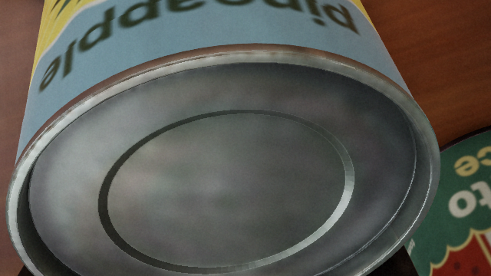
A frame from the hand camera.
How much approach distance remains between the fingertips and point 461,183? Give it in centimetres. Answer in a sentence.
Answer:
Point 461,183 is 2.5cm ahead.
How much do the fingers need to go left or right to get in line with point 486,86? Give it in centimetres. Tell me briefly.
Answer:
Maybe 7.1cm right.
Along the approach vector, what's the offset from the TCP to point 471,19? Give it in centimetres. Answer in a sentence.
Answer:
It's 3.6cm.
